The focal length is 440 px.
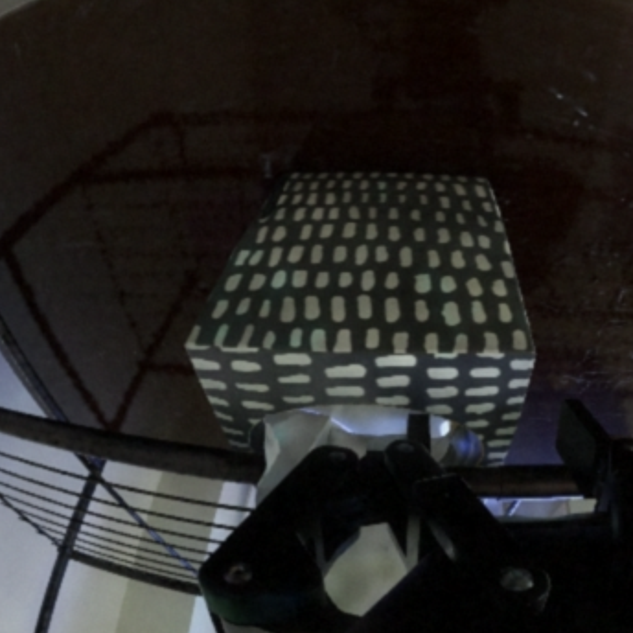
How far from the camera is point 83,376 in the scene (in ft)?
1.328

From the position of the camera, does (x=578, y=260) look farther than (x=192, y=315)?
No

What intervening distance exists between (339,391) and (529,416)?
26.8 cm

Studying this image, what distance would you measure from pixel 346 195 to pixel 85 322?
0.874ft

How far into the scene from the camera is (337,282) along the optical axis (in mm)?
149

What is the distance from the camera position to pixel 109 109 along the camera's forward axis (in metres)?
0.222

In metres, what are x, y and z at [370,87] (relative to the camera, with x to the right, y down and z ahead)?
(0.022, -0.111, 0.194)

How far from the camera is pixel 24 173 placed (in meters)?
0.259

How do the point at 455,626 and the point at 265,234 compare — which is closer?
the point at 455,626

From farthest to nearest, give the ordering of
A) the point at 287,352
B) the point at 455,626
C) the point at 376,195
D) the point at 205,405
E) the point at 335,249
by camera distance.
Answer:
the point at 205,405 > the point at 376,195 > the point at 335,249 > the point at 287,352 > the point at 455,626

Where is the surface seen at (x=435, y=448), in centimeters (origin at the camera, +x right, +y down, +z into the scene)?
(4.4, 5.1, 16.0)

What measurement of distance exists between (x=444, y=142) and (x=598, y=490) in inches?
6.84

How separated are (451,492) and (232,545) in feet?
0.153

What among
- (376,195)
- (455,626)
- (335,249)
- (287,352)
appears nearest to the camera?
(455,626)

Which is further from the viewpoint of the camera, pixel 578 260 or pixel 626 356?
pixel 626 356

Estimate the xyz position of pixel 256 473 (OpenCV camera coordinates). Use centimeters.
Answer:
(-2.4, 5.9, 16.1)

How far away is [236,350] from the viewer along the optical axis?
5.37 inches

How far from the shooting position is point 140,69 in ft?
0.668

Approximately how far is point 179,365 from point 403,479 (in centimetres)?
29.5

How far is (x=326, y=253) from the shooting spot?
0.163 meters

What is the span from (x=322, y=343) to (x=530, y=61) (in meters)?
0.164

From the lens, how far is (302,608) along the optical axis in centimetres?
6.6

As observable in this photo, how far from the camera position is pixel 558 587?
60mm
